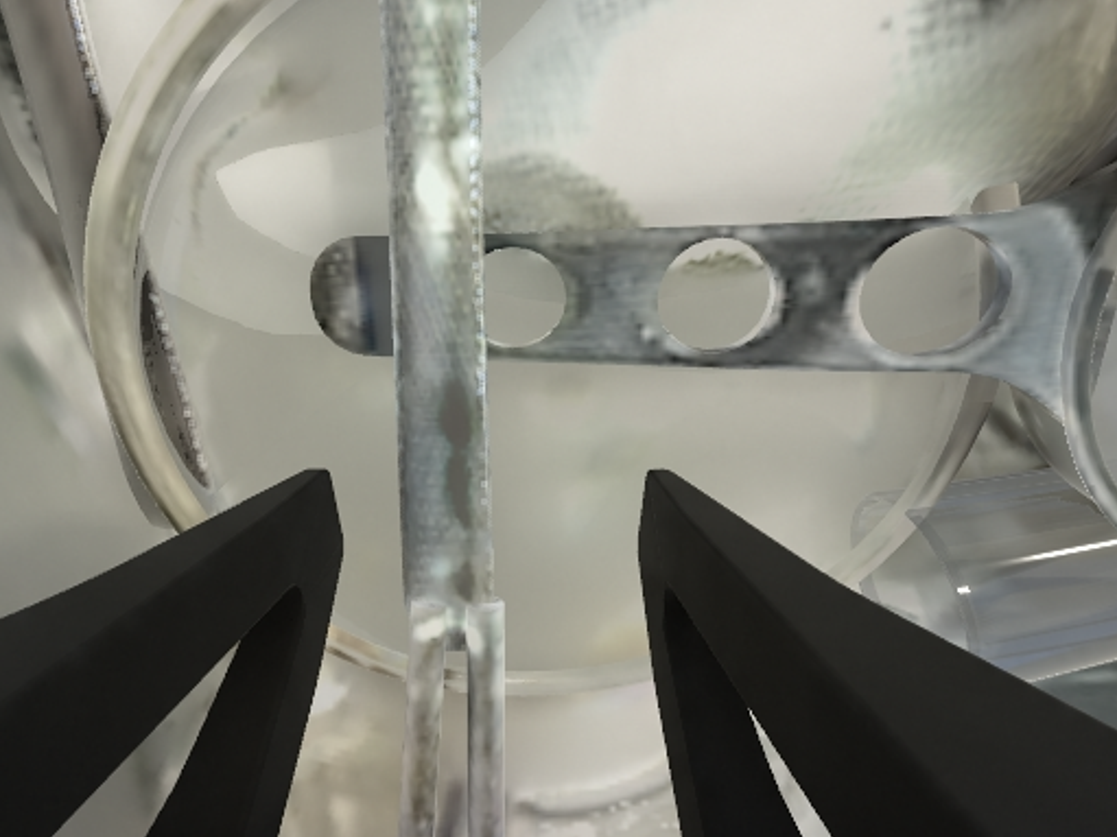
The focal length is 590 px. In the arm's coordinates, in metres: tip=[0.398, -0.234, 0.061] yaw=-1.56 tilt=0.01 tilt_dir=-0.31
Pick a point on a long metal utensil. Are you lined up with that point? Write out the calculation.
Long metal utensil: pixel (442, 296)
Where the gripper would land: (500, 357)
Error right in the picture ≈ -0.006 m
Error up in the picture ≈ 0.025 m
Picture right, in the arm's axes = (cos(yaw), sin(yaw)) = (cos(-1.56), sin(-1.56)) = (0.011, -1.000)
Picture up, in the arm's axes = (-sin(yaw), cos(yaw)) = (1.000, 0.011)
Move = error right * picture right + error up * picture up = -0.006 * (0.011, -1.000) + 0.025 * (1.000, 0.011) = (0.025, 0.006) m
Goal = tip + move = (0.398, -0.234) + (0.025, 0.006) = (0.423, -0.228) m
Length of the move = sqrt(0.025^2 + 0.006^2) = 0.026 m
Lined up (within 0.02 m)? 0.026 >= 0.02, so no
